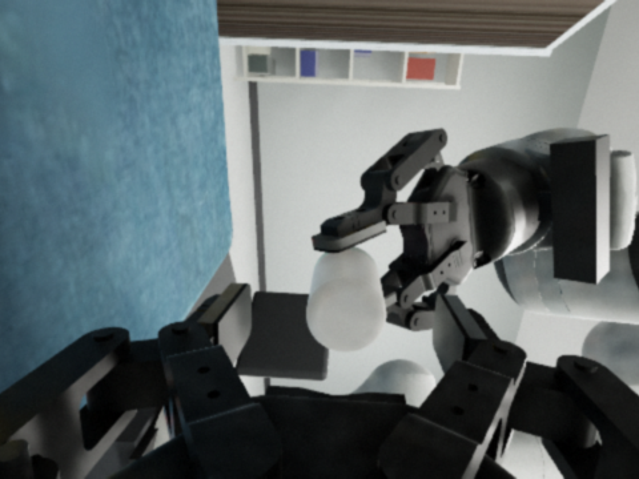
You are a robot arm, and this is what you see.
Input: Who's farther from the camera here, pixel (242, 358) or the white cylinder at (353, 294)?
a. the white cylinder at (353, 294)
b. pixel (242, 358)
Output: b. pixel (242, 358)
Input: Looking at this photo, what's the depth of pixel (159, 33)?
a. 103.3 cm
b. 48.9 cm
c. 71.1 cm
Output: b. 48.9 cm
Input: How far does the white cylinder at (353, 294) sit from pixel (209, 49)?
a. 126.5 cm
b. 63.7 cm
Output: b. 63.7 cm
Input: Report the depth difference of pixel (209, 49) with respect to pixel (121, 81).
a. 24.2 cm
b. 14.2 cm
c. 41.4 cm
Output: a. 24.2 cm
